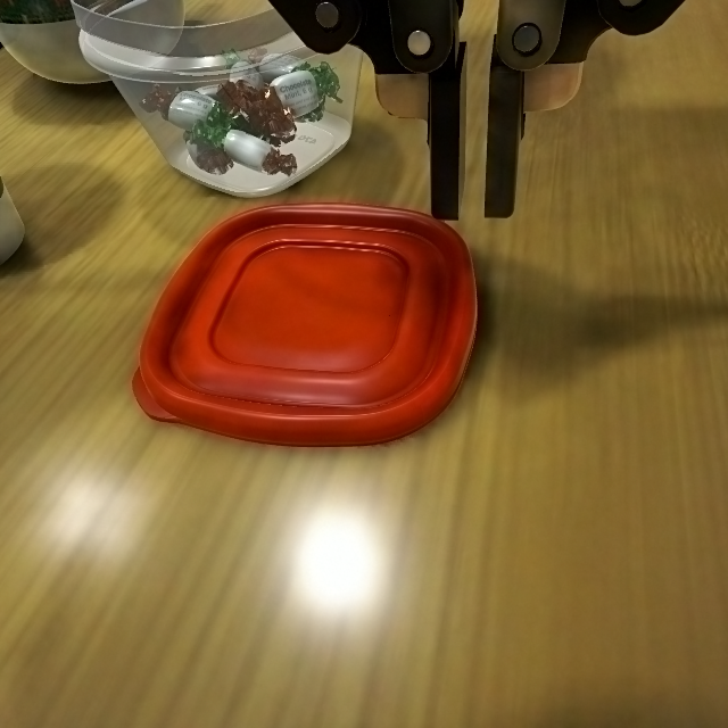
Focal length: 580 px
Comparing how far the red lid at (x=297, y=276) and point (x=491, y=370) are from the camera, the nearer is point (x=491, y=370).
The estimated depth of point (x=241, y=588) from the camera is 14.8 cm.
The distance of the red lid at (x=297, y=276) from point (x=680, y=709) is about 17.1 cm.
